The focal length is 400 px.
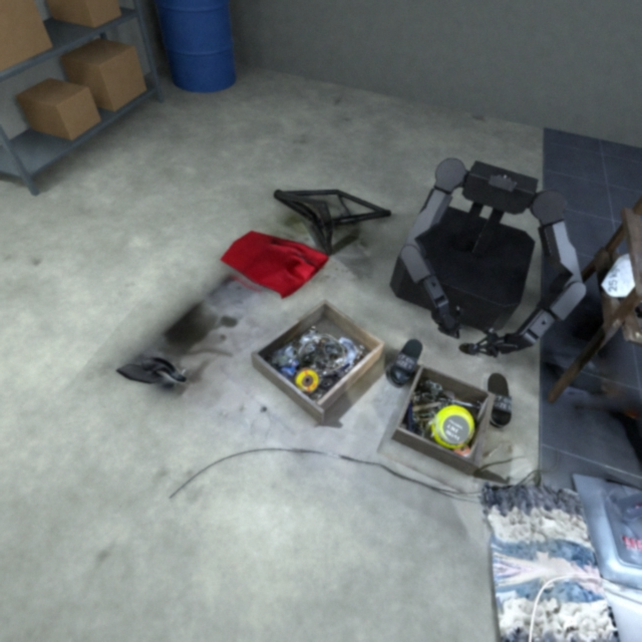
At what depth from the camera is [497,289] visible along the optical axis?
6.229 feet

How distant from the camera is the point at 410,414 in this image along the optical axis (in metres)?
1.71

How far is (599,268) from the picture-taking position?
5.800ft

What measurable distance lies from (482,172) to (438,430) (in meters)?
1.06

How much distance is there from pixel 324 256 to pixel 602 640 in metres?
1.92

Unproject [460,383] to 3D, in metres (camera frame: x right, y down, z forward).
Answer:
(0.606, 0.272, 1.746)

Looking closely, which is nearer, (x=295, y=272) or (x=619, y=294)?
(x=619, y=294)

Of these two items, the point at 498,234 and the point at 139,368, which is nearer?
the point at 139,368

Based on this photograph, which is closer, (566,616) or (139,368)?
(566,616)

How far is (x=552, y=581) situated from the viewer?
1.36 metres

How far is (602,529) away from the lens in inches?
58.26

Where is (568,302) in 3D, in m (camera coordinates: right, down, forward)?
(1.003, -0.075, 1.634)

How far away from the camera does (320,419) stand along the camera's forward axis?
1.67 meters

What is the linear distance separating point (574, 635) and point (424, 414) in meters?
0.83

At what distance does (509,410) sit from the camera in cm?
173.6

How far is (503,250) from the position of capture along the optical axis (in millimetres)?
2072

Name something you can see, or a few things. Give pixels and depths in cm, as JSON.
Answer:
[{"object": "wooden tool box", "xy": [399, 436], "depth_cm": 163.3}, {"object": "red cloth", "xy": [262, 261], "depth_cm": 219.5}]

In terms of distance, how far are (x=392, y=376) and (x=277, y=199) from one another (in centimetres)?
141.5
